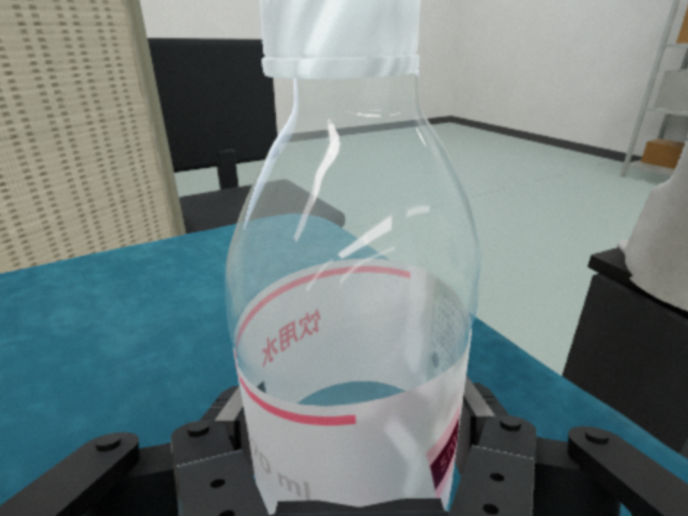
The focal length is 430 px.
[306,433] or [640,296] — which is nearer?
[306,433]

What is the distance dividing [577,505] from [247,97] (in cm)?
157.6

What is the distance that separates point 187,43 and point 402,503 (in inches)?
60.03

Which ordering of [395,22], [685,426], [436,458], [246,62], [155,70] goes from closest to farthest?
[395,22] → [436,458] → [685,426] → [155,70] → [246,62]

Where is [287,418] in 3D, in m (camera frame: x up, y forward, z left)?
(-0.033, 0.090, 0.012)

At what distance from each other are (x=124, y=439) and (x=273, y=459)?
0.114 ft

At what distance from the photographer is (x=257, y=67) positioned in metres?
1.473

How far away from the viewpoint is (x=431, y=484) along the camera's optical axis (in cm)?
10.5

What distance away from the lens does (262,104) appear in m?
1.530

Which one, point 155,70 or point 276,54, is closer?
point 276,54

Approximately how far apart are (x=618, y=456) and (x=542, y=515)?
0.89 inches

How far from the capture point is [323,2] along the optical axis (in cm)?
7.1

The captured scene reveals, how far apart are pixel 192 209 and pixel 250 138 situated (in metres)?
0.362

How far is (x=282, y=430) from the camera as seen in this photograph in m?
0.093

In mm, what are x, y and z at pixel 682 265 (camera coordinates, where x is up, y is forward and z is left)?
(-6, 379, -313)

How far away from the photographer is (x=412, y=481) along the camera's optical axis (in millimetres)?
99

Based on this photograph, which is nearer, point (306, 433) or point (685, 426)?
point (306, 433)

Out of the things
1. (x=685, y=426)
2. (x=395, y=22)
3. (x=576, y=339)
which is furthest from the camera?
(x=576, y=339)

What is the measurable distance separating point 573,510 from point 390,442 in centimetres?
4.5

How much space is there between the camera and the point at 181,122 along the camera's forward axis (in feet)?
4.649

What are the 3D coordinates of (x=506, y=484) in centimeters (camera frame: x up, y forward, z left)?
(-4.0, 7.4, -2.9)

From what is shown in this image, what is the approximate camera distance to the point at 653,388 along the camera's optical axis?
0.419 meters

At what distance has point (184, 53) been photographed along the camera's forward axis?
134.3 cm
